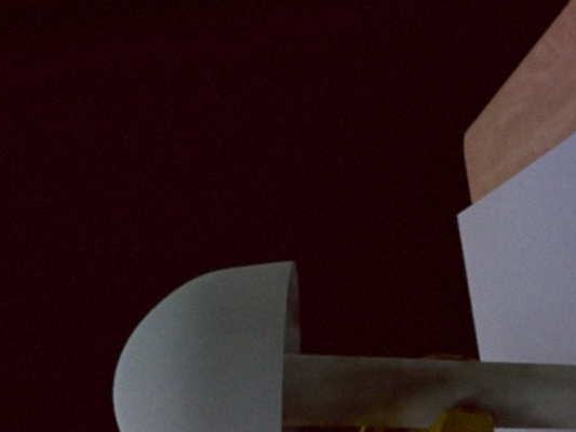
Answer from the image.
Question: is the spot at pixel (0, 320) further away than 8 feet from cam
Answer: Nope

Question: Is the spot at pixel (348, 49) nearer the camera than the spot at pixel (162, 305), or is it the reverse?
Answer: The spot at pixel (162, 305)

Question: Judging by depth only, is the spot at pixel (96, 179) nearer to the viewer than the spot at pixel (203, 375)?
Answer: Nope

Question: What's the range from the camera to the spot at pixel (101, 29)? Report lengths in feet.
Answer: 6.2 feet

Question: What's the depth to the spot at pixel (384, 188)? Report lengths in feet.
Answer: 6.2 feet

Question: The spot at pixel (348, 49) and the spot at pixel (162, 305): distance? Report lengths in feet.
Answer: 5.5 feet

Question: Give an estimate of the distance between the spot at pixel (384, 188) and the spot at pixel (203, 375). Report lengths in feet.
Answer: 5.5 feet

